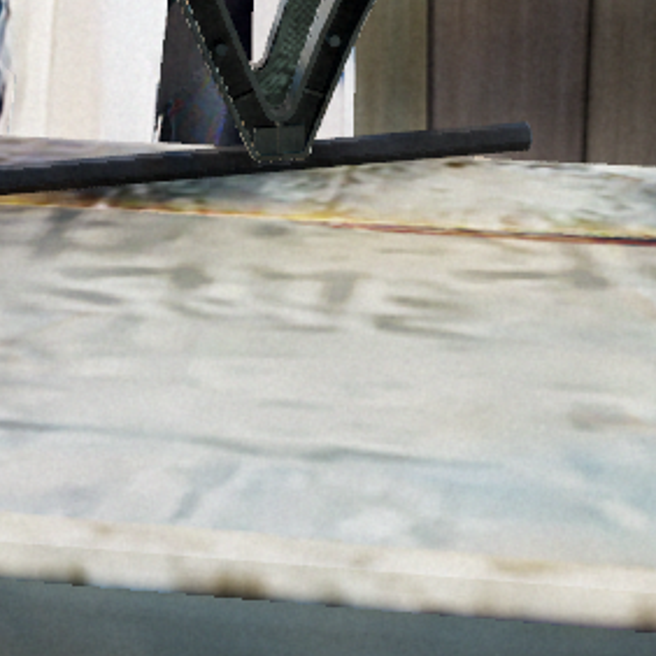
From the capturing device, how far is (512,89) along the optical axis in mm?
2192

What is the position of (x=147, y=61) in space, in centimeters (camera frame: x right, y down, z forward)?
(-15.8, -23.3, 144.0)

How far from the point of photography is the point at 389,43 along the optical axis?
2187mm

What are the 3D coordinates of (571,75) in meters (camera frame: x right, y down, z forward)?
(0.321, -0.333, 2.170)

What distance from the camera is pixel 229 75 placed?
0.374 metres

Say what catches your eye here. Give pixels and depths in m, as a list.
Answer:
- black pencil [189, 166]: 0.405 m

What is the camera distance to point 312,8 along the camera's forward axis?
0.405m

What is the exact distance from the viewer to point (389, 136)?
0.414m

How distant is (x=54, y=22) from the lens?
4.583 ft

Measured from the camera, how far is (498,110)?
2208mm

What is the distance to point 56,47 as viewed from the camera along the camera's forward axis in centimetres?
140.0
